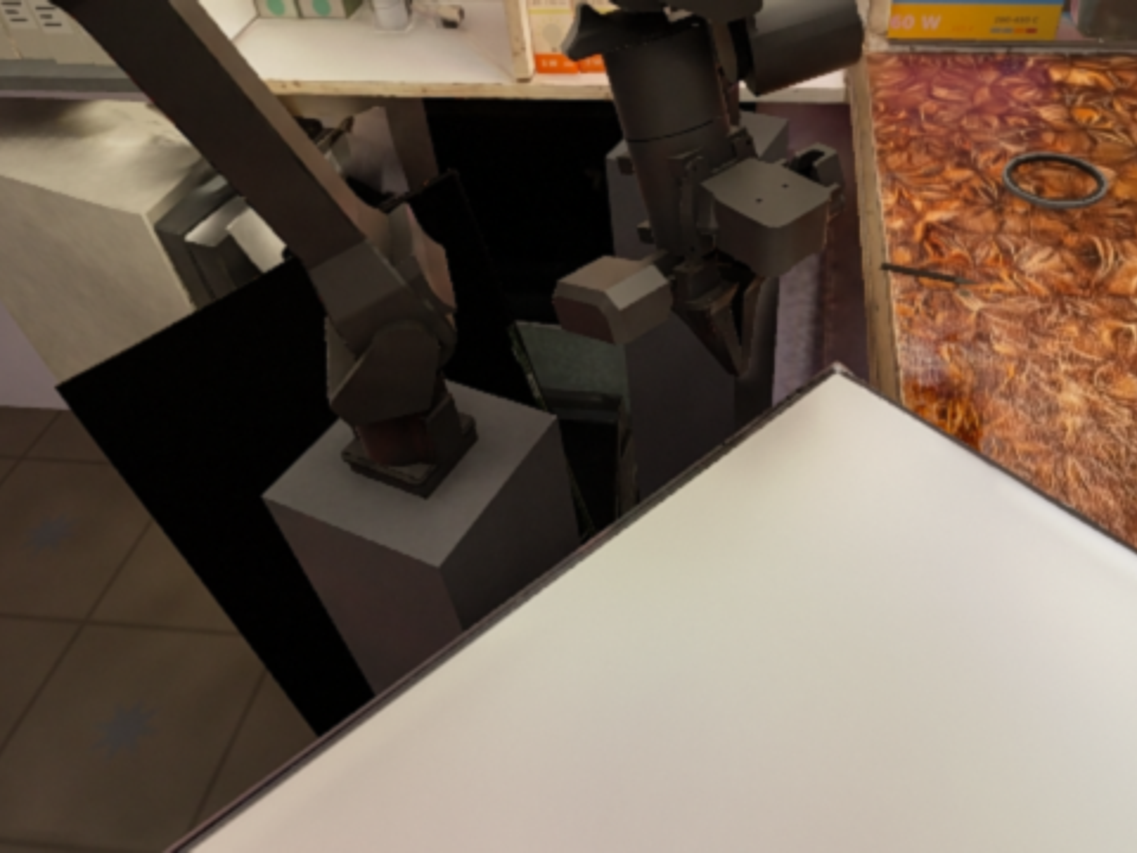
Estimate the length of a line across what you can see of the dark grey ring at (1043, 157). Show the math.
Physical size ≈ 9.3 cm
Opposite edges: (1002, 180), (1107, 180)
Apparent size = 1107 − 1002 = 105 px
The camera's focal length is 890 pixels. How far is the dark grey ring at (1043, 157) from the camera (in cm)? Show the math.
Distance from the camera = focal length × physical size / apparent size = 890 × 9.3 / 105 = 78.8 cm
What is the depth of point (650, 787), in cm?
37.7
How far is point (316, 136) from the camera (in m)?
1.35
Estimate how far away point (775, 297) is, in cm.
106.4
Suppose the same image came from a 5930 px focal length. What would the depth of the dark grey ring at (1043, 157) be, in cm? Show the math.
Distance from the camera = focal length × physical size / apparent size = 5930 × 9.3 / 105 = 525.2 cm
